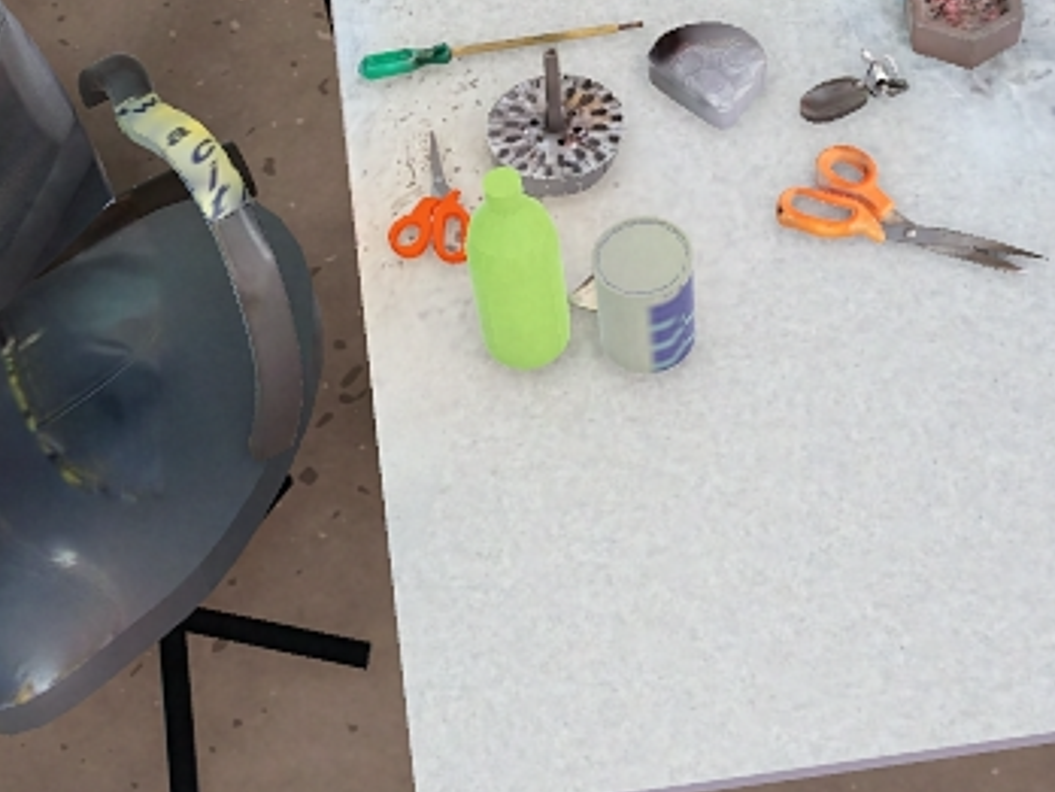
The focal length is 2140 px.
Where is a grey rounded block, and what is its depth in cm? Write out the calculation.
Position in the image: (710, 65)
Opposite edges: (661, 33), (755, 96)
Size in the image = sqrt((755 - 661)^2 + (96 - 33)^2) = 113 px
Actual size ≈ 11.5 cm
Depth = focal length * actual size / size in the image = 2140 * 11.5 / 113 = 217.8 cm
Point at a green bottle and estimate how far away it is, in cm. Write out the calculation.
Position in the image: (529, 250)
Opposite edges: (473, 292), (563, 274)
Size in the image = sqrt((563 - 473)^2 + (292 - 274)^2) = 92 px
Actual size ≈ 8.0 cm
Depth = focal length * actual size / size in the image = 2140 * 8.0 / 92 = 186.1 cm
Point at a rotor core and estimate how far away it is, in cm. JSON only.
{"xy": [586, 116], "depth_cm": 205.4}
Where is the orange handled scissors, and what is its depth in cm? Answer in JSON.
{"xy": [441, 213], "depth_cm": 204.8}
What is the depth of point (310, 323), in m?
2.40
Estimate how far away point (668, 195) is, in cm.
202.5
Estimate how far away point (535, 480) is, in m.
1.90
